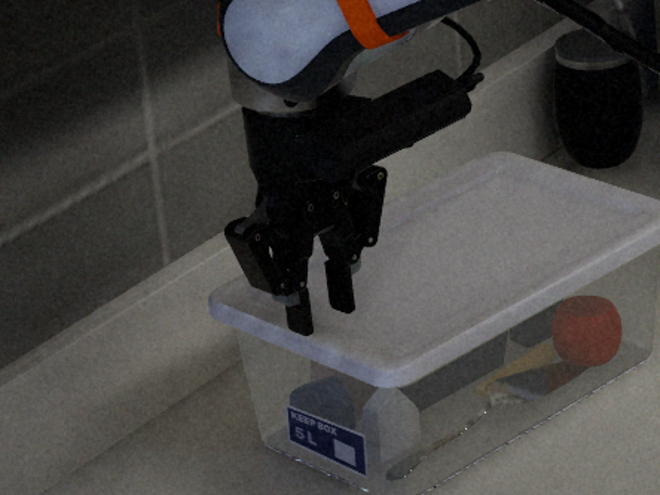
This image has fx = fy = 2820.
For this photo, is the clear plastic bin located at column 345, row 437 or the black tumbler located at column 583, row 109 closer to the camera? clear plastic bin
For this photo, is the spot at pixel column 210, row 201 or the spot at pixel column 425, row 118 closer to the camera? spot at pixel column 425, row 118
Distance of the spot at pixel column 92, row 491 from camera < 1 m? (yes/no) no
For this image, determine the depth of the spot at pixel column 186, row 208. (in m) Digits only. 2.23
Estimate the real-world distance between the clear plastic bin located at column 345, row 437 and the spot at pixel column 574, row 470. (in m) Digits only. 0.17
